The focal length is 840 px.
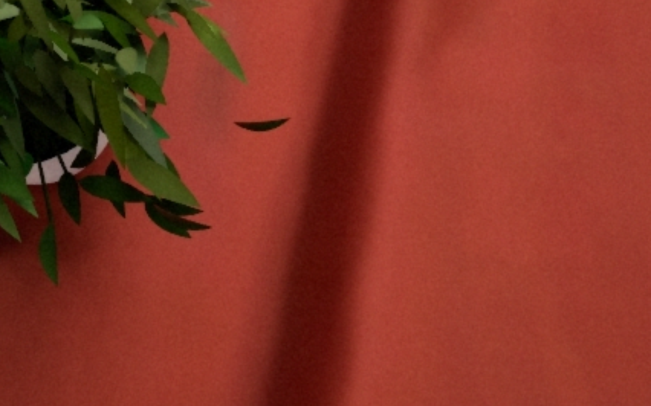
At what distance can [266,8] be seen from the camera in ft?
1.48

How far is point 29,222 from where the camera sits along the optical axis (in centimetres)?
40.9

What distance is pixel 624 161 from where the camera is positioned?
44.5cm

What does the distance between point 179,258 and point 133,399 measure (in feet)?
0.23

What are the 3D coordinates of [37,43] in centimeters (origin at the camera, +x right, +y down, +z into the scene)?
(-9.2, -5.1, 25.8)

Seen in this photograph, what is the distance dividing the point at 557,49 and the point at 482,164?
0.08 m

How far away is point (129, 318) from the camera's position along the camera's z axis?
411 mm

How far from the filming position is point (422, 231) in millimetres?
411

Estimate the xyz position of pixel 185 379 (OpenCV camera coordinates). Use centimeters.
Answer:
(-6.8, 8.4, 41.2)

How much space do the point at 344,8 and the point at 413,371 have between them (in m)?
0.20

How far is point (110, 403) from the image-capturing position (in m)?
0.40

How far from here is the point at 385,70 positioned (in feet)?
1.42

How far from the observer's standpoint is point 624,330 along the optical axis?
1.396 ft

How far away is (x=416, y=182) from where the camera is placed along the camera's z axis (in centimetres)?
41.6

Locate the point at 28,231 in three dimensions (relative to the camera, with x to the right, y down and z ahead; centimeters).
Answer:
(-14.6, 1.4, 40.8)
